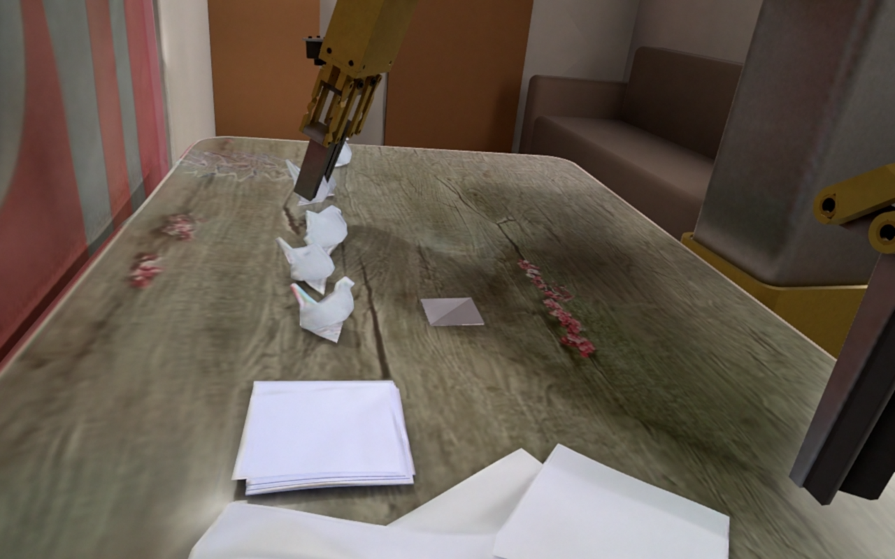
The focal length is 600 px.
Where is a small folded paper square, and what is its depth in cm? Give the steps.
Pixel: (461, 309)
Endpoints: (425, 312), (478, 311)
Size in the image = √((478 − 425)² + (312 − 311)²) = 53 px
True size ≈ 4.4 cm
Depth = focal length × true size / size in the image = 600 × 4.4 / 53 = 49.8 cm
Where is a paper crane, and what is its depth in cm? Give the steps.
Pixel: (316, 274)
Endpoints: (279, 247), (330, 275)
Size in the image = √((330 − 279)² + (275 − 247)²) = 58 px
True size ≈ 4.9 cm
Depth = focal length × true size / size in the image = 600 × 4.9 / 58 = 50.7 cm
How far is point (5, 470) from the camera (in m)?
0.299
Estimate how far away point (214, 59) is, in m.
1.803
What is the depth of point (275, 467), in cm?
30.9
